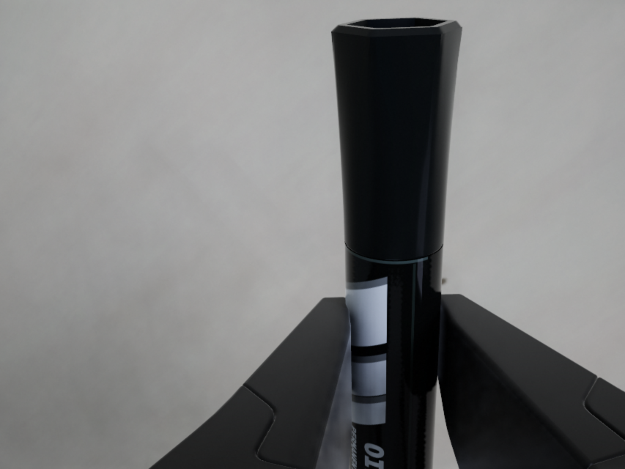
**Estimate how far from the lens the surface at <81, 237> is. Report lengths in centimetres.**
23.7 centimetres

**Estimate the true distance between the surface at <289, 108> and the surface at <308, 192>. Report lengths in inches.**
1.0 inches

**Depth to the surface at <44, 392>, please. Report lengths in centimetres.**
27.2 centimetres

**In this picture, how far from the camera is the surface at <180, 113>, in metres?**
0.207 metres

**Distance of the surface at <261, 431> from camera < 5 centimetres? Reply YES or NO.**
NO

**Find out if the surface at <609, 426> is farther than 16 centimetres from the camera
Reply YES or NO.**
NO

